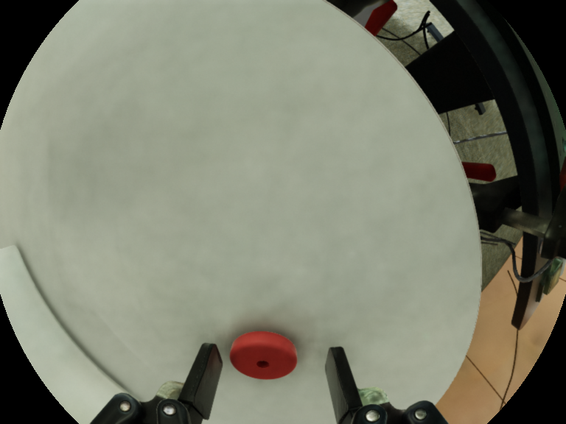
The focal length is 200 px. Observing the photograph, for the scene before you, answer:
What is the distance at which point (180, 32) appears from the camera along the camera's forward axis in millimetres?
65

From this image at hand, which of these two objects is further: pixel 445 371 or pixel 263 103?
pixel 445 371

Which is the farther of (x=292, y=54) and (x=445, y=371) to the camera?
(x=445, y=371)

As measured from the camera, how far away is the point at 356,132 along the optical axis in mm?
77

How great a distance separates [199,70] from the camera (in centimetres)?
7.0

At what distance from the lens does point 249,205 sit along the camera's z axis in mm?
82

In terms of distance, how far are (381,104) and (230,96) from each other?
0.07 m

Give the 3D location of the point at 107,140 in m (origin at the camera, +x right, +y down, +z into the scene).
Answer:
(-0.093, -0.038, 0.075)

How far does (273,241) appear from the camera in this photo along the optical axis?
0.09 m

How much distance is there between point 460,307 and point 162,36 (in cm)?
25.7

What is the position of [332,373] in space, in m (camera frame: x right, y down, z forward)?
(0.023, 0.076, 0.072)

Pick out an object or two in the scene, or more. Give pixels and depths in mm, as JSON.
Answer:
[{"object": "dark cord", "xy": [498, 239], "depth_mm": 137}]

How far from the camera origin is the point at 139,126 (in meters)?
0.07

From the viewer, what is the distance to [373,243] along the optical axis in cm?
8.6

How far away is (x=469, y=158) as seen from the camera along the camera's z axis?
767 millimetres

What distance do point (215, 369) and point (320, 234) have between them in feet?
0.28

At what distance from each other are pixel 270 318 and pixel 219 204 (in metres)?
0.06

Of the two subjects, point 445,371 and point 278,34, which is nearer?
point 278,34
